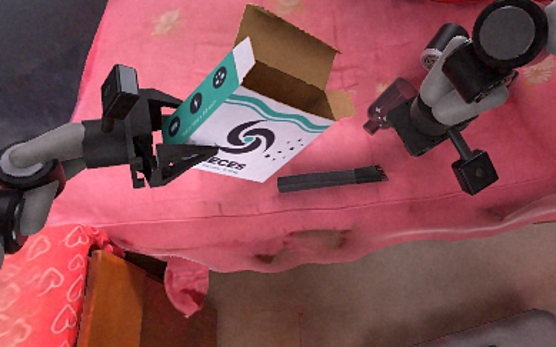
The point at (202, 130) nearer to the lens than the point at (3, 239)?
No

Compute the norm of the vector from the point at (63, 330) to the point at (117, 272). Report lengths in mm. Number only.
124

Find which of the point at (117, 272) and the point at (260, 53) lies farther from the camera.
point at (117, 272)

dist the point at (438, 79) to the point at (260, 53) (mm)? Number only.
204

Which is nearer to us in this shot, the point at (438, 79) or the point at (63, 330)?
point at (438, 79)

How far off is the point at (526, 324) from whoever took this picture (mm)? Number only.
772

